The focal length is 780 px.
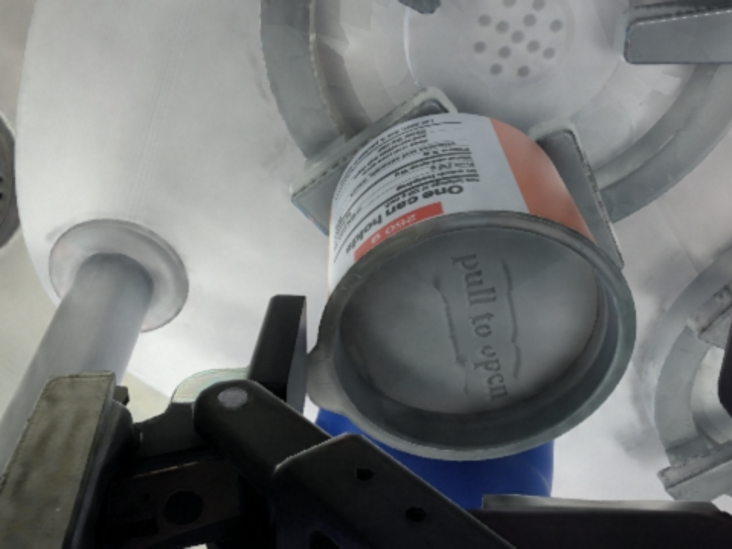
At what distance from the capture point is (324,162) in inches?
8.20

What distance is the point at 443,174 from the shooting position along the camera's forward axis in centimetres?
16.5

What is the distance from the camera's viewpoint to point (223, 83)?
216 mm

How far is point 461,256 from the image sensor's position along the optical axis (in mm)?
165

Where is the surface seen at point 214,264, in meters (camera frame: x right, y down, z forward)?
(-0.049, -0.003, 0.251)

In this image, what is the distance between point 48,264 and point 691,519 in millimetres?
214

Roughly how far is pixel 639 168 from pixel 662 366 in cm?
7.6

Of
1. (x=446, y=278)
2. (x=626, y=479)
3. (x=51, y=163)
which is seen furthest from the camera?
(x=626, y=479)

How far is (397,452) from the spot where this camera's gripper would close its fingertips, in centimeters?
5.6

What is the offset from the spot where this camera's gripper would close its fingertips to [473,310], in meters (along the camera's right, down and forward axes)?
(-0.006, -0.001, 0.001)

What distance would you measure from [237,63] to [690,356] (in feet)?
0.559

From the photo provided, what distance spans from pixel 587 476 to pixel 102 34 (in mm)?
236

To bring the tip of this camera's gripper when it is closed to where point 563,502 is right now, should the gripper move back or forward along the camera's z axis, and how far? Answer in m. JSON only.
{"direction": "back", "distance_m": 0.072}

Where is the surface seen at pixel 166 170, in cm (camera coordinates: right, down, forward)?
(-6.0, -3.1, 23.2)

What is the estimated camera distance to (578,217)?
6.62 inches

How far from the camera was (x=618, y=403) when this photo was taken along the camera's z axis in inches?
11.22

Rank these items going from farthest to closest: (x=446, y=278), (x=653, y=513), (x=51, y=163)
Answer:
(x=51, y=163), (x=446, y=278), (x=653, y=513)

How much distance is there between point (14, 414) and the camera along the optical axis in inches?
7.47

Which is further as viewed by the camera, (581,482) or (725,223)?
(581,482)

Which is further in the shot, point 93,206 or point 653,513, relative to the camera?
point 93,206

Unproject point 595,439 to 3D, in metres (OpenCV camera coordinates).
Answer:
(0.087, 0.062, 0.296)

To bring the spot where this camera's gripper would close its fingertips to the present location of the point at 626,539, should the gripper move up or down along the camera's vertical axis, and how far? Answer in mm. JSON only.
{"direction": "down", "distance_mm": 23}

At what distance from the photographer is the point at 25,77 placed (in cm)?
21.6

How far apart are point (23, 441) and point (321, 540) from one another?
3.9 centimetres

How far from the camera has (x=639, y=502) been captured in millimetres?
100

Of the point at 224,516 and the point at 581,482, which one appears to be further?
the point at 581,482
